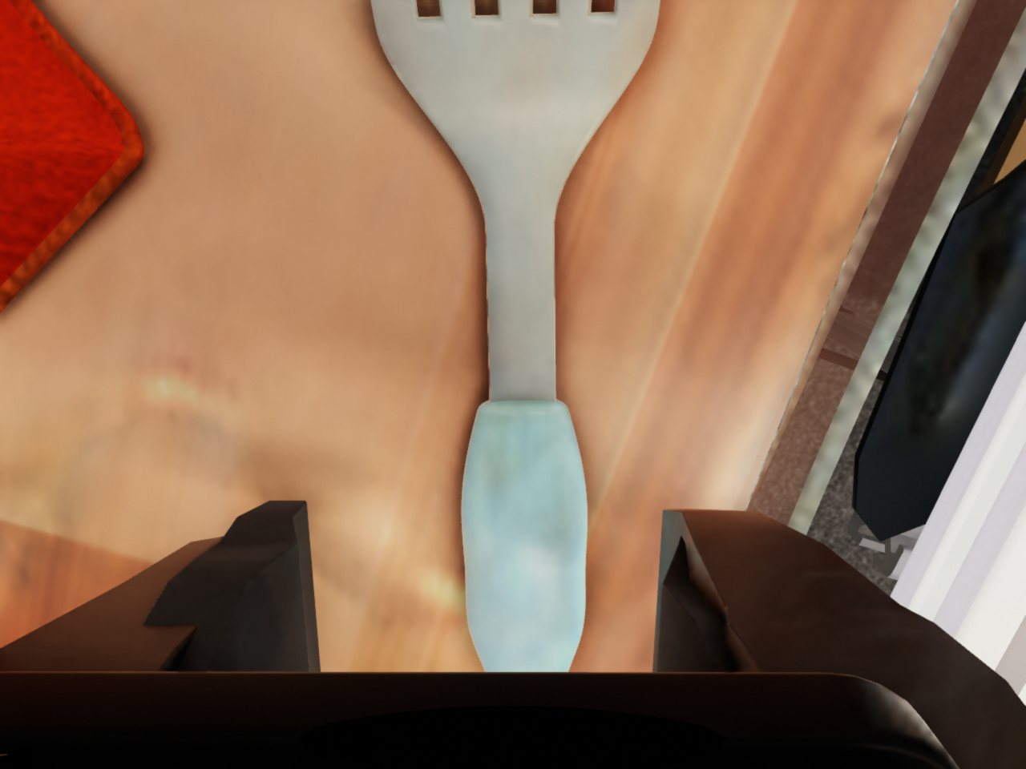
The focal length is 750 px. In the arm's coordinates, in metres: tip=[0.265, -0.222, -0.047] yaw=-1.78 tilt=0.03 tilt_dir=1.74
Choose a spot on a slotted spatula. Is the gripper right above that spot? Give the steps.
Slotted spatula: at (560, 65)
Where the gripper would land: (496, 526)
Error right in the picture ≈ 0.008 m
Error up in the picture ≈ 0.059 m
Picture right, in the arm's axes = (cos(yaw), sin(yaw)) = (cos(-1.78), sin(-1.78)) = (-0.208, -0.978)
Picture up, in the arm's axes = (-sin(yaw), cos(yaw)) = (0.978, -0.208)
Move = error right * picture right + error up * picture up = 0.008 * (-0.208, -0.978) + 0.059 * (0.978, -0.208) = (0.056, -0.020) m
New position = tip + move = (0.265, -0.222) + (0.056, -0.020) = (0.321, -0.242) m
Length of the move = sqrt(0.056^2 + (-0.020)^2) = 0.059 m
Lined up (within 0.02 m)? 0.059 >= 0.02, so no
